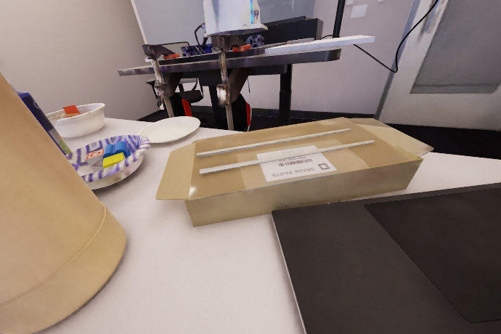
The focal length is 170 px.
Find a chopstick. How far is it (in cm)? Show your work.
Position in the image: (225, 167)
Endpoints: (199, 172), (374, 141)
Size in the image = sqrt((374 - 199)^2 + (172 - 141)^2) = 178 px
Physical size ≈ 21.7 cm
Depth = focal length * physical size / size in the image = 170 * 21.7 / 178 = 20.7 cm
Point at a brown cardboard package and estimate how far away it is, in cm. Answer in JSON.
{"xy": [325, 175], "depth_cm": 17.7}
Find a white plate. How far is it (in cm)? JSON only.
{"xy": [188, 125], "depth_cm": 45.4}
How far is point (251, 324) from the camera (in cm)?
12.2
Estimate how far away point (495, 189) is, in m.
0.179
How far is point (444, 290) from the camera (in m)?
0.116
